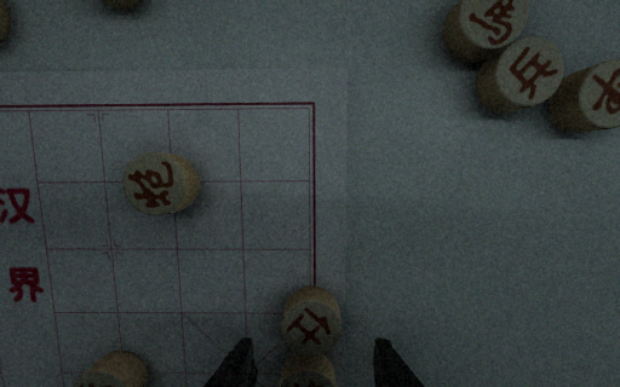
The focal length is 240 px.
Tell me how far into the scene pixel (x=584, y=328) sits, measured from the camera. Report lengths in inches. 4.4
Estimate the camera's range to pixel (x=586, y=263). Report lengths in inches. 4.3
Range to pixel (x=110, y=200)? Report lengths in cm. 10.7
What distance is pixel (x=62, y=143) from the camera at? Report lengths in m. 0.105
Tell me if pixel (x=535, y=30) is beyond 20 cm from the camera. nope
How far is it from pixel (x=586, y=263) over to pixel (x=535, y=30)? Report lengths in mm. 104
